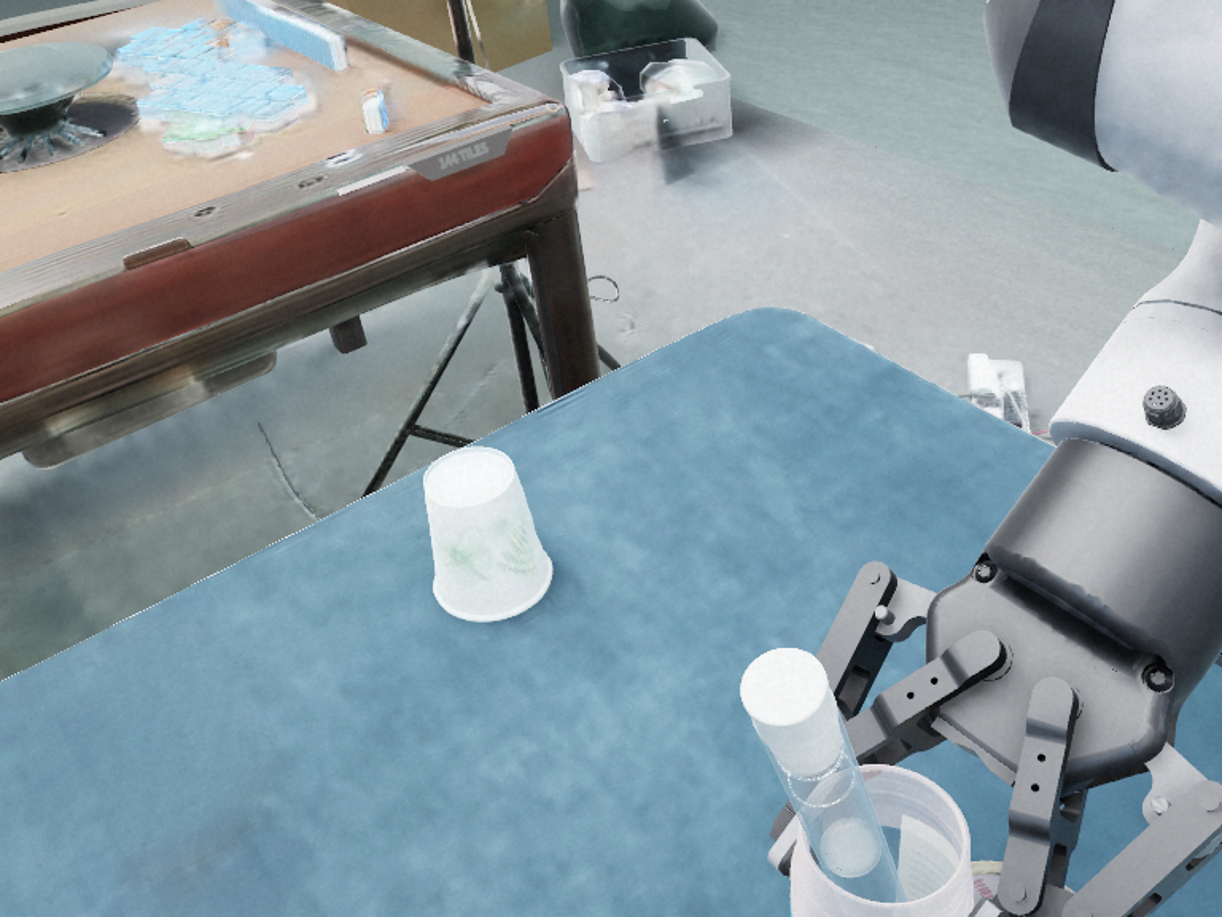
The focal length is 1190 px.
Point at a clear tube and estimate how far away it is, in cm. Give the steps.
Pixel: (864, 874)
Edges: (805, 832), (873, 805)
Apparent span = √((873 - 805)² + (832 - 805)²) = 73 px
Actual span ≈ 2.0 cm
Distance from the camera = focal length · actual span / apparent span = 1190 · 2.0 / 73 = 32.6 cm
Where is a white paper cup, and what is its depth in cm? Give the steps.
Pixel: (492, 569)
Edges: (480, 447), (496, 620)
Apparent span = √((496 - 480)² + (620 - 447)²) = 174 px
Actual span ≈ 10.4 cm
Distance from the camera = focal length · actual span / apparent span = 1190 · 10.4 / 174 = 71.1 cm
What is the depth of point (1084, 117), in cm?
30.8
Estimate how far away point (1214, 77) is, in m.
0.280
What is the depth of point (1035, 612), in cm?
37.7
